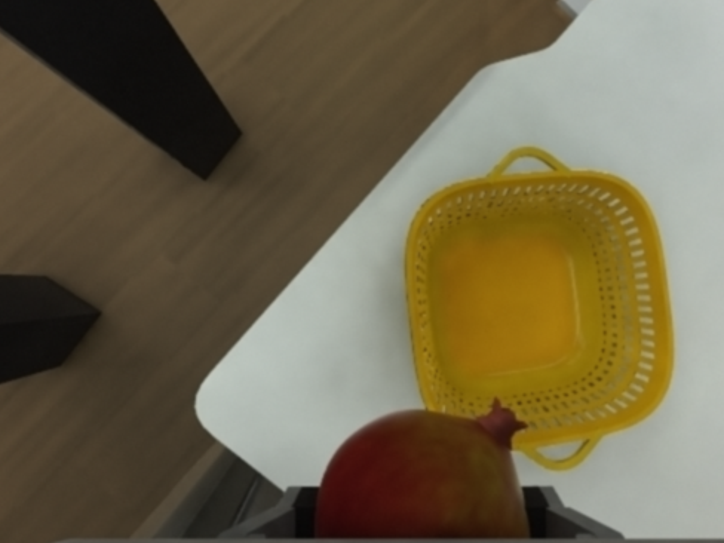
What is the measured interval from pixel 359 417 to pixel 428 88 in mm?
973

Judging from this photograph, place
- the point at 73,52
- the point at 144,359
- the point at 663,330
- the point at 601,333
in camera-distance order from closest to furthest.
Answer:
1. the point at 663,330
2. the point at 601,333
3. the point at 73,52
4. the point at 144,359

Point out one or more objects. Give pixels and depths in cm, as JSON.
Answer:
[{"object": "yellow plastic basket", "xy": [518, 321], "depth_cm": 41.3}]

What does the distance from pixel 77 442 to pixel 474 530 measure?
1.215 metres

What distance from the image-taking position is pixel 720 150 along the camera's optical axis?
1.395ft

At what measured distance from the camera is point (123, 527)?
3.695 ft

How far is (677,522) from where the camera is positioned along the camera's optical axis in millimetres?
415

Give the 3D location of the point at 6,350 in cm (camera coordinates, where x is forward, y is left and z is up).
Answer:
(88.5, 58.0, -13.0)

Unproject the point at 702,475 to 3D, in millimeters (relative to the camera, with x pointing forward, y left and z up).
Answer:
(417, -317, -190)

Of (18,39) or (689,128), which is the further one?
(18,39)

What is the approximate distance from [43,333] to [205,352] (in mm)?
299

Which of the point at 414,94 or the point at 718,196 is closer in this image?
the point at 718,196

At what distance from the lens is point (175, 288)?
3.747 feet

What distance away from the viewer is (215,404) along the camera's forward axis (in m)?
0.404

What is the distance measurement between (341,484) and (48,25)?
22.55 inches

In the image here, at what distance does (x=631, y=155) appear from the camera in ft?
1.384

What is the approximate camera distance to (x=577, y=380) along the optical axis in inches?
15.55

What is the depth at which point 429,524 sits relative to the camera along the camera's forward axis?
0.130 metres
